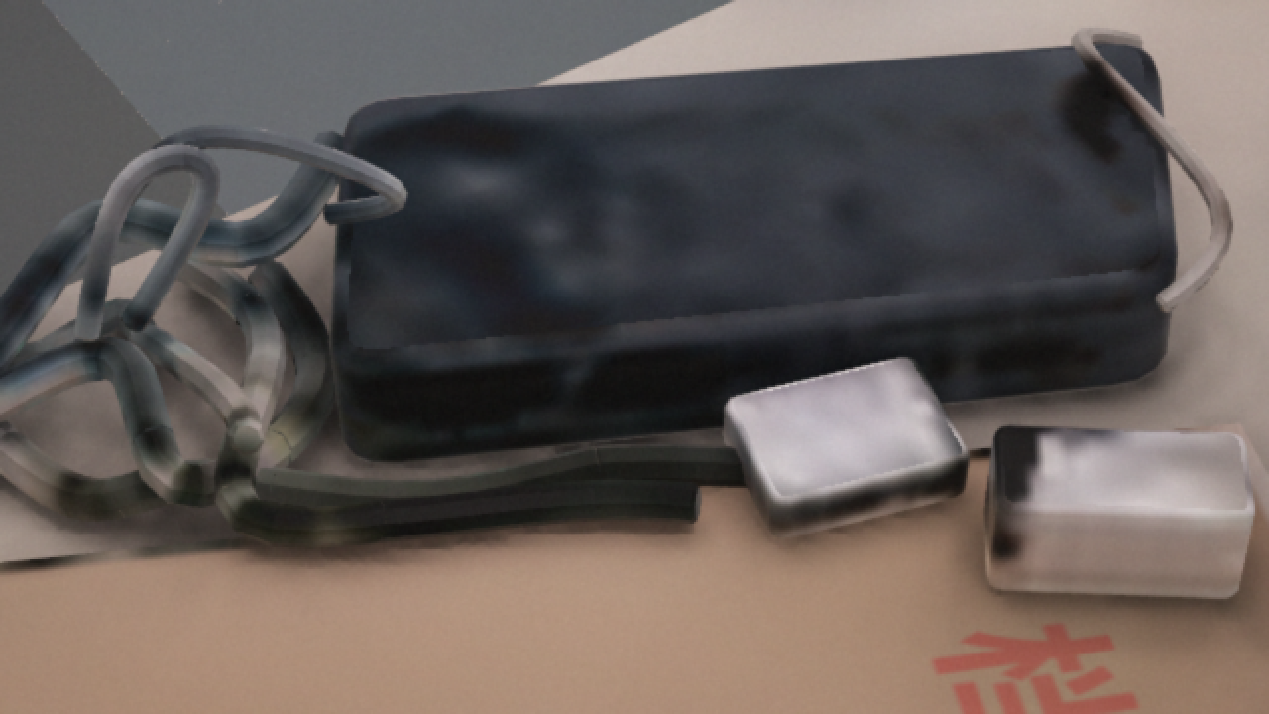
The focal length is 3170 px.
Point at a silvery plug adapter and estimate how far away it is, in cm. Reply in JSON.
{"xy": [809, 449], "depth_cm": 76.2}
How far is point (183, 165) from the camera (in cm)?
73.8
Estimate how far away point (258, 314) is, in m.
0.806
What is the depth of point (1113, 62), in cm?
84.2
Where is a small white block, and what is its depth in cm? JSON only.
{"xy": [1127, 480], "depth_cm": 73.3}
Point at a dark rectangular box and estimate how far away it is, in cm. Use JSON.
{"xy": [804, 231], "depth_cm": 79.8}
